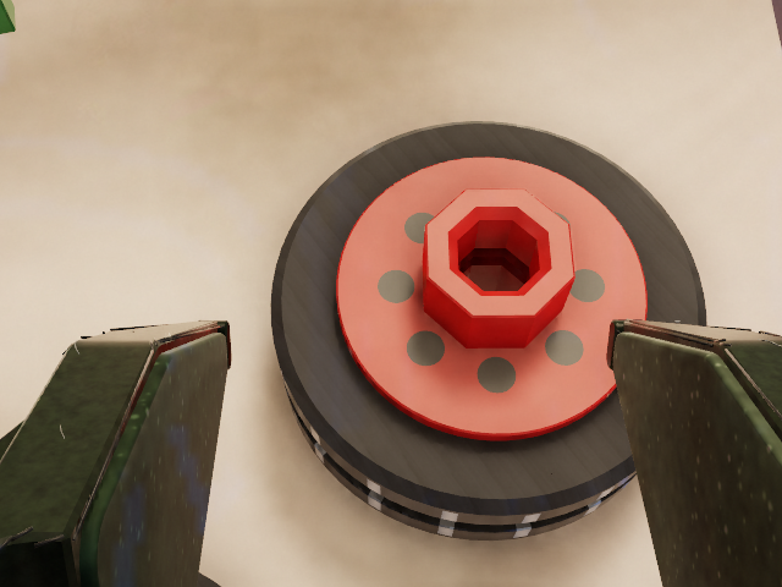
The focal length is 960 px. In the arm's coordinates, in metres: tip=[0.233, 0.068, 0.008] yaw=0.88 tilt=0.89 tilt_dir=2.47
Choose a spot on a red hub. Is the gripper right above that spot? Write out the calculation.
Red hub: pixel (515, 296)
Spot straight below the gripper: (410, 442)
Gap right in the picture ≈ 0.015 m
Gap up in the picture ≈ 0.016 m
Picture right, in the arm's axes = (cos(yaw), sin(yaw)) = (cos(0.88), sin(0.88)) = (0.637, 0.771)
Picture up, in the arm's axes = (-sin(yaw), cos(yaw)) = (-0.771, 0.637)
Move = gap right * picture right + gap up * picture up = 0.015 * (0.637, 0.771) + 0.016 * (-0.771, 0.637) = (-0.003, 0.022) m
Goal = tip + move = (0.233, 0.068) + (-0.003, 0.022) = (0.230, 0.090) m
Distance to move = sqrt((-0.003)^2 + 0.022^2) = 0.022 m
Lined up (within 0.02 m)? 0.022 >= 0.02, so no
